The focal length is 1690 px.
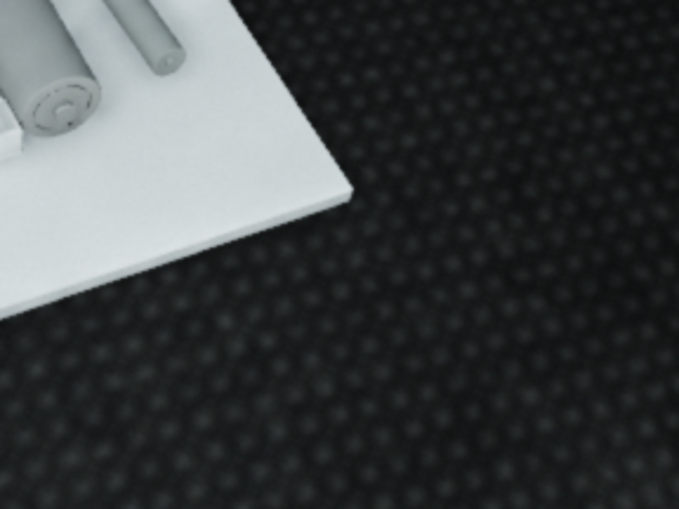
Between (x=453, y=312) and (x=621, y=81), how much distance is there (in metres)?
0.148

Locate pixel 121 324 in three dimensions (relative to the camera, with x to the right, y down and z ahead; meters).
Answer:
(-0.078, 0.025, 0.600)

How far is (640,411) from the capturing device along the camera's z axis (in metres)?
0.620

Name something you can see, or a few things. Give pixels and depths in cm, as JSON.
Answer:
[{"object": "thick gray cylinder", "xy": [1, 24], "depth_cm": 62.4}, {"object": "thin gray rod", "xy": [149, 31], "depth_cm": 65.5}]

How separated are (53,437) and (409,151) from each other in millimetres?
192

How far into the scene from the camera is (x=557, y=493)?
0.594 metres

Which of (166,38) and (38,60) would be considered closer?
(38,60)

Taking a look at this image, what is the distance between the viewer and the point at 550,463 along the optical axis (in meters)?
0.600

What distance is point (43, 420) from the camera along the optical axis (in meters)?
0.571

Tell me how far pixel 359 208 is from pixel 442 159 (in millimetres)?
45

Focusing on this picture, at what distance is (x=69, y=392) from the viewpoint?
580mm

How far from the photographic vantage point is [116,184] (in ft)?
2.057

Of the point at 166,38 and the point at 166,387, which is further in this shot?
the point at 166,38

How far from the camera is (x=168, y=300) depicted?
610mm

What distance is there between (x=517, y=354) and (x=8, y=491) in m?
0.193

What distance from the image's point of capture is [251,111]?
25.99 inches

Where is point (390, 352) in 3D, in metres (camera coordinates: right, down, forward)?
(0.018, 0.035, 0.615)
